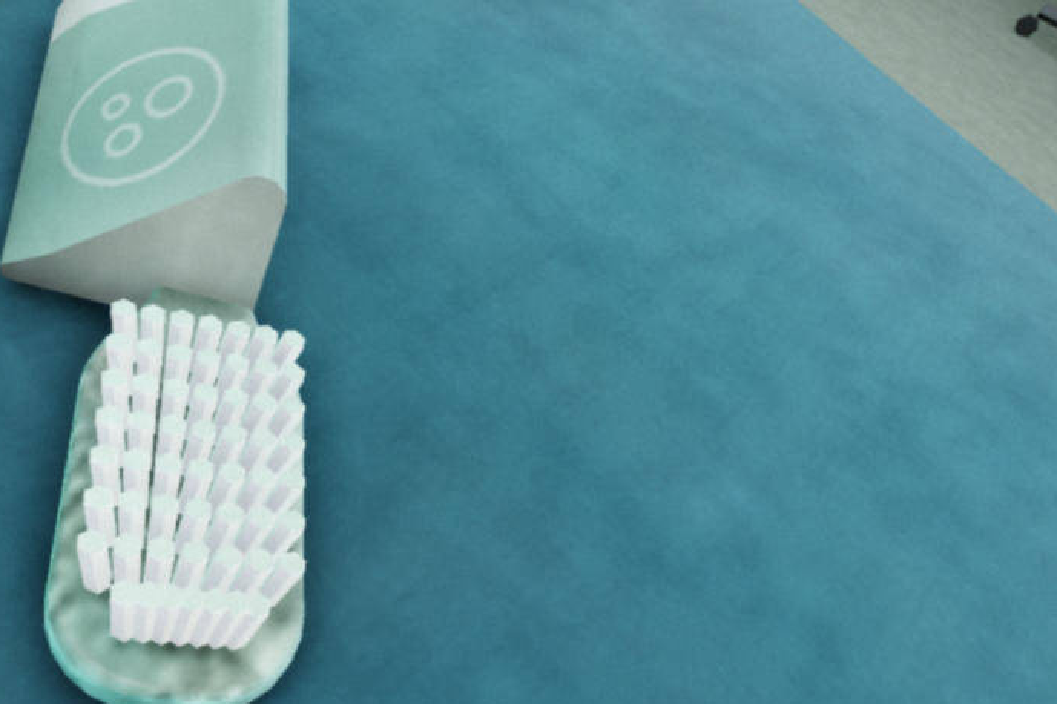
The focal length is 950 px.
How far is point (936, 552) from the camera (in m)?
0.198
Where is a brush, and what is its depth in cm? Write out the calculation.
Location: (218, 444)
Opposite edges: (63, 485), (305, 523)
Size in pixels = √((305 - 63)² + (523 - 485)²) = 245 px
Physical size ≈ 3.4 cm
Depth = focal length · physical size / size in pixels = 950 · 3.4 / 245 = 13.2 cm
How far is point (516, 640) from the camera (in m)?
0.151
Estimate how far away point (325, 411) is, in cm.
16.4
